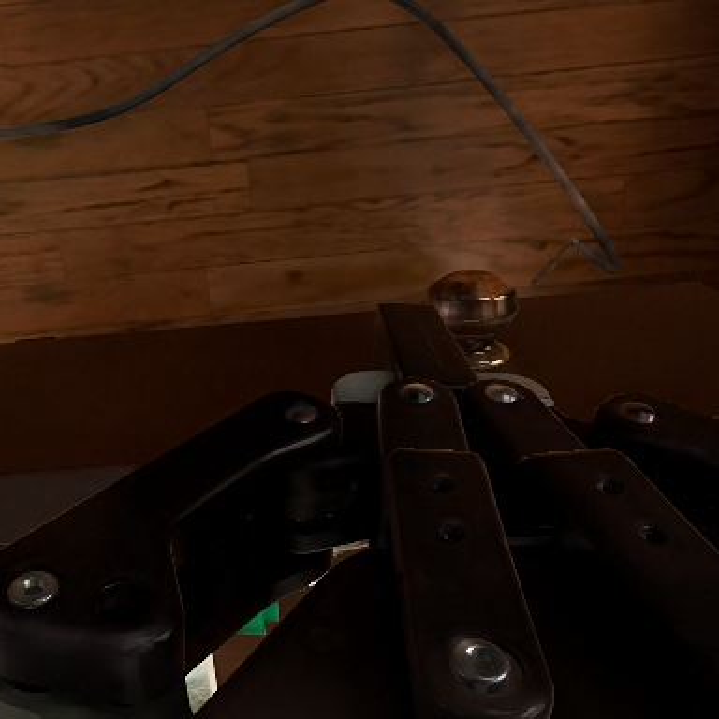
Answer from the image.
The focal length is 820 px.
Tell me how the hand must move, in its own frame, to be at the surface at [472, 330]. Right by 32mm, down by 21mm and forward by 54mm.
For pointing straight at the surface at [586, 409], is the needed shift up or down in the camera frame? Down.
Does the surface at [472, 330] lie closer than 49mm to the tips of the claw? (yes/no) No.
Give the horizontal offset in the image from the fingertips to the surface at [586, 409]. Right by 54mm.
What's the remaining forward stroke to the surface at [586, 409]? 24mm.
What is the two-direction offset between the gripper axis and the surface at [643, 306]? Right by 100mm and down by 32mm.
